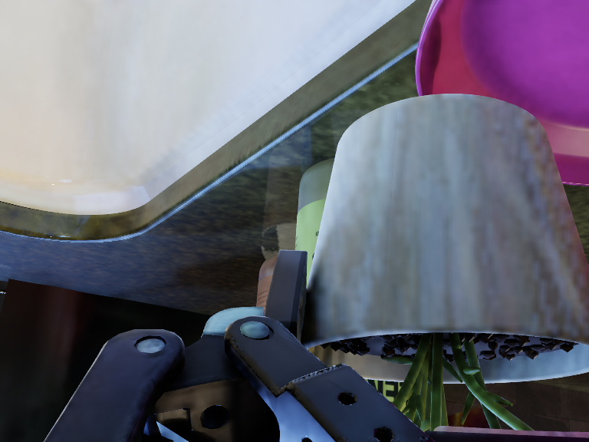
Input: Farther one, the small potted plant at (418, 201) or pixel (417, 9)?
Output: Pixel (417, 9), it's more distant.
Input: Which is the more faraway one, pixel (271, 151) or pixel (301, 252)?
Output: The more distant is pixel (271, 151).
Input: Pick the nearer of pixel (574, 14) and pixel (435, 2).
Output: That's pixel (435, 2).
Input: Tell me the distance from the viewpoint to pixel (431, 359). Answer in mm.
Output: The depth is 163 mm.
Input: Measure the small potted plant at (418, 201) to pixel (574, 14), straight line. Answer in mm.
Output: It comes to 107 mm.
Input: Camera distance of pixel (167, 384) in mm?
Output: Depth: 109 mm.
